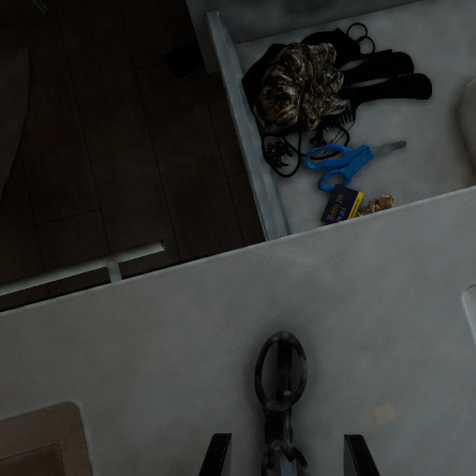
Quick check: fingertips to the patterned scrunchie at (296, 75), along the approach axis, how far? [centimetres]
27.5

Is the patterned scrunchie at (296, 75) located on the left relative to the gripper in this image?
nope

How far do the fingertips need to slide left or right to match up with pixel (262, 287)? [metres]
left 0.012

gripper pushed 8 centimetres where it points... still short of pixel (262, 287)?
nope

